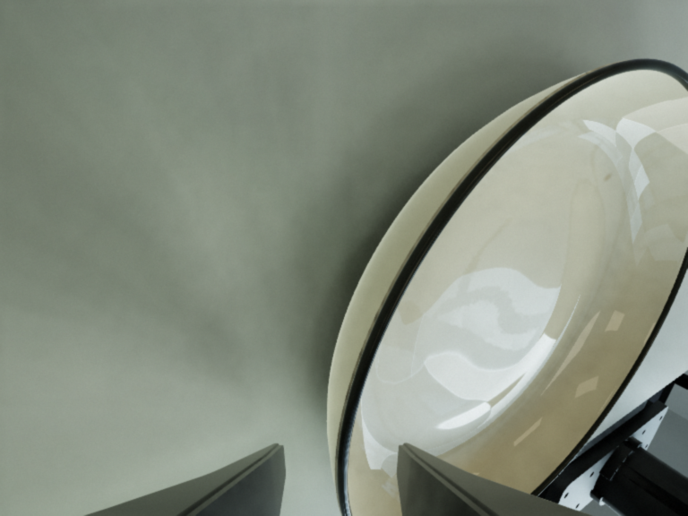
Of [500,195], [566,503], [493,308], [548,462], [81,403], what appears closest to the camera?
[81,403]

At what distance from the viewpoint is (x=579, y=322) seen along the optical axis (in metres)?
0.190

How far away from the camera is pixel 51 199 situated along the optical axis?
68 millimetres

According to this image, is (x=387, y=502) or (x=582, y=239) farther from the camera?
(x=582, y=239)

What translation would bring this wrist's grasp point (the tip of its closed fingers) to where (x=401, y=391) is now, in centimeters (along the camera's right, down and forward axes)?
(2.1, -0.5, 3.4)

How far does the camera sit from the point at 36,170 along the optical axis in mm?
66

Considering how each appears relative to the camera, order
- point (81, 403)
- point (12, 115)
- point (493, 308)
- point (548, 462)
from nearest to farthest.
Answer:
1. point (12, 115)
2. point (81, 403)
3. point (493, 308)
4. point (548, 462)

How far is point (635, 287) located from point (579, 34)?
0.400ft

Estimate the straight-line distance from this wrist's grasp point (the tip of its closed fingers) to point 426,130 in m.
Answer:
0.094

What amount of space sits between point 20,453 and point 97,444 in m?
0.014

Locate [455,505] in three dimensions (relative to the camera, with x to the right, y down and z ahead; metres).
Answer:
(0.016, 0.035, 0.053)

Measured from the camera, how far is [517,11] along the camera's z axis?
0.109m

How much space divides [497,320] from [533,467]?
0.087m

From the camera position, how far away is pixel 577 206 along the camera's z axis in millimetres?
150

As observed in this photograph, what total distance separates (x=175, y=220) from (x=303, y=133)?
0.035m

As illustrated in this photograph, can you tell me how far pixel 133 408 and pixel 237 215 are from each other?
0.054 meters

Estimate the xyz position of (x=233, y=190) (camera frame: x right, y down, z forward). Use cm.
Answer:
(-2.5, -1.5, 8.5)

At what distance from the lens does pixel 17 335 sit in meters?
0.073

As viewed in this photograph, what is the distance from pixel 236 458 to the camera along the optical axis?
0.115m

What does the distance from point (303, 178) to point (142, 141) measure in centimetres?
3.6

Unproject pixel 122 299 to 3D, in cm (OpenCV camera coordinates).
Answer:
(-4.8, 0.9, 8.1)

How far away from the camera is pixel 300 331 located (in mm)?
110

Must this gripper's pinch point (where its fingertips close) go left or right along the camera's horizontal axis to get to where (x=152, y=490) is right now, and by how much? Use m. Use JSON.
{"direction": "left", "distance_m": 0.052}

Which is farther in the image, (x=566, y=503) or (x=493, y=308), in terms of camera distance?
(x=566, y=503)

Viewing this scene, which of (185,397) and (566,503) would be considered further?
(566,503)

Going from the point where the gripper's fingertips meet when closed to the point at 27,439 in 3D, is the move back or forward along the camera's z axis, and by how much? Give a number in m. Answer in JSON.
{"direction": "back", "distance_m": 0.019}

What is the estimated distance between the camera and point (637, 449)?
337mm
